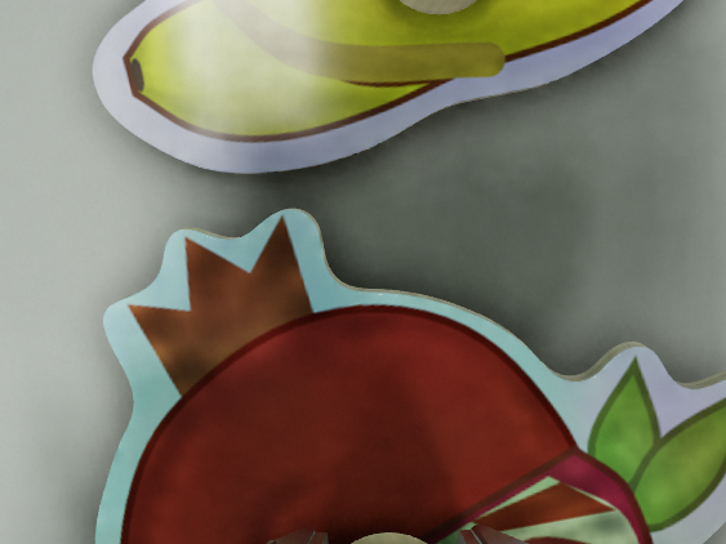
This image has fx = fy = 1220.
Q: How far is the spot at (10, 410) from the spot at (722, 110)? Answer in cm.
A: 9.1
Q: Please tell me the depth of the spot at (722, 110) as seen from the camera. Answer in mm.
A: 144
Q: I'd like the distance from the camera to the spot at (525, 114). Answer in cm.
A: 14.3
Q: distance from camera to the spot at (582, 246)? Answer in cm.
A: 14.4
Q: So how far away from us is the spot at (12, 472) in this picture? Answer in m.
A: 0.144
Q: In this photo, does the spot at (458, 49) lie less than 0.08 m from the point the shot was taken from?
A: no
